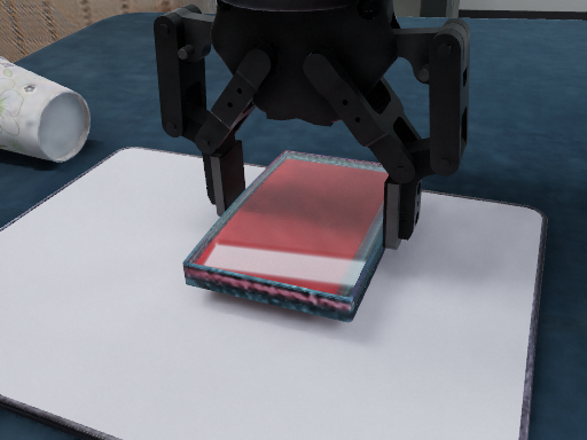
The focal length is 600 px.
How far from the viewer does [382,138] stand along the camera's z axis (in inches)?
9.99

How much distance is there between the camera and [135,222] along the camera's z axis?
348 mm

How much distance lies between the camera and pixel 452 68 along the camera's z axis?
229 mm

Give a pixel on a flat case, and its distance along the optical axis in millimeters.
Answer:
[273,228], 292 millimeters

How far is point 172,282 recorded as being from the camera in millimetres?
299

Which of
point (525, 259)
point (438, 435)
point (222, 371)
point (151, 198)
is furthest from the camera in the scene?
point (151, 198)

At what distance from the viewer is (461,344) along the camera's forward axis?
0.836 ft

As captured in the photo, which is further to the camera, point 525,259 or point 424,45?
point 525,259

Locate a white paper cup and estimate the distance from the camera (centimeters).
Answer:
(30, 114), 40.2 centimeters

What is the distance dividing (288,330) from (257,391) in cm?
3.7

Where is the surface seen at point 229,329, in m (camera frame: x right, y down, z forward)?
(-0.029, 0.049, 0.268)

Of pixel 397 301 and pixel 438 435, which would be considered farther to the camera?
pixel 397 301

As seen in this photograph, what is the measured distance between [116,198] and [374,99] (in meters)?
0.18

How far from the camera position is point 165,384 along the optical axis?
24.2 centimetres

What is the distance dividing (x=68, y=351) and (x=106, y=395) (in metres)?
0.04

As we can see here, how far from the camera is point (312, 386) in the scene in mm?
238

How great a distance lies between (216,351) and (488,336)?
11.8 centimetres

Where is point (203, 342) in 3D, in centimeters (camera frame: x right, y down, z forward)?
(-3.9, 5.4, 26.2)

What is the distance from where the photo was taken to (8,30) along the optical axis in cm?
94.6
